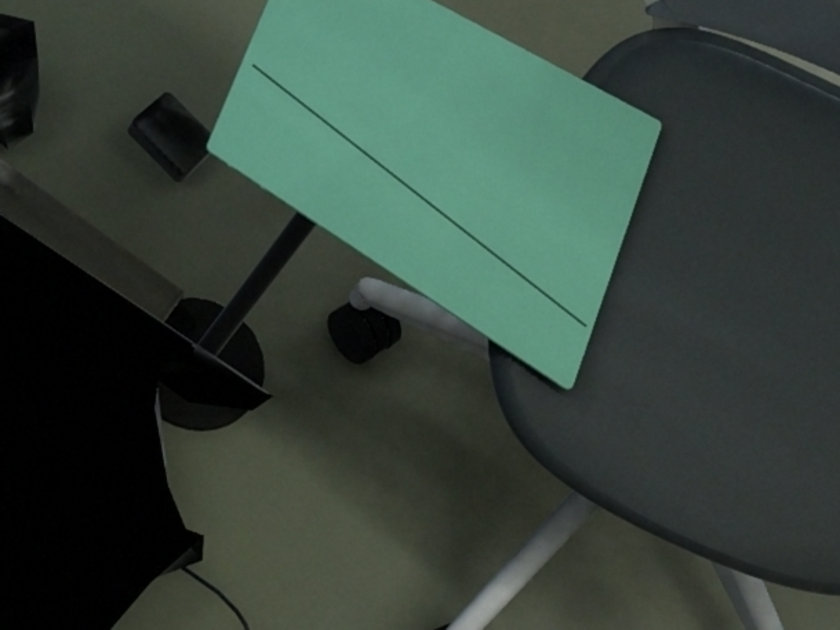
the green rectangular sheet located at [505, 225] depth value: 3.31 m
